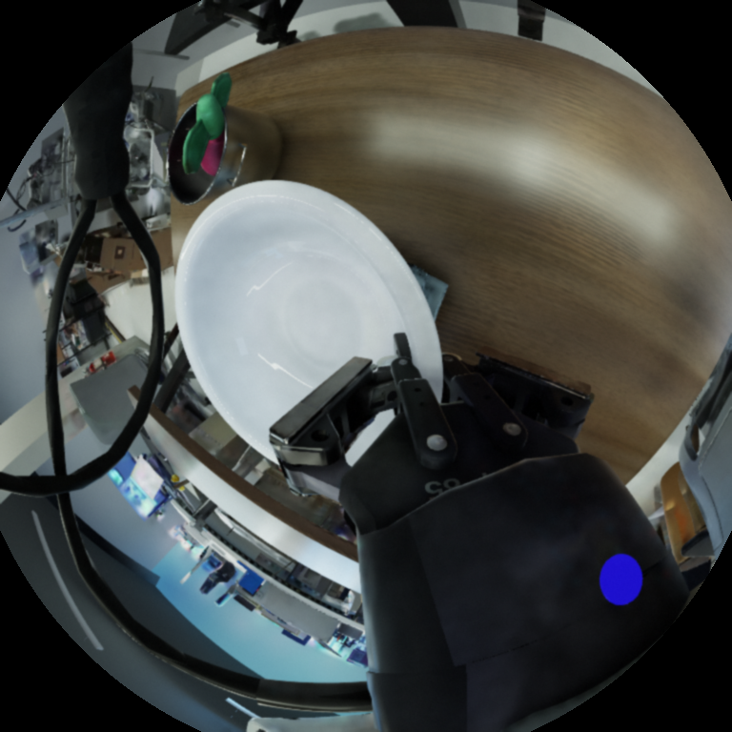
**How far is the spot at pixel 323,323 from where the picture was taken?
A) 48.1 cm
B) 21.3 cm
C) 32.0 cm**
B

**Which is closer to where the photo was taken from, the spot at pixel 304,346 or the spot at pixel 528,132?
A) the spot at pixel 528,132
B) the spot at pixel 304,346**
A

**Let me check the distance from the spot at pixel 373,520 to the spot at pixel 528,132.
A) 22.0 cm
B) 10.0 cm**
A

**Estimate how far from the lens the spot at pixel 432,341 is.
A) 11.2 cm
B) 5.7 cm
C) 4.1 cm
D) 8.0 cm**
A

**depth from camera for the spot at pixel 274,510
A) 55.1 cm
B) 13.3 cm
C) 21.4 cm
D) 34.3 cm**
C

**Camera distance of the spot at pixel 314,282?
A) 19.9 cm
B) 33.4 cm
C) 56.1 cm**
A

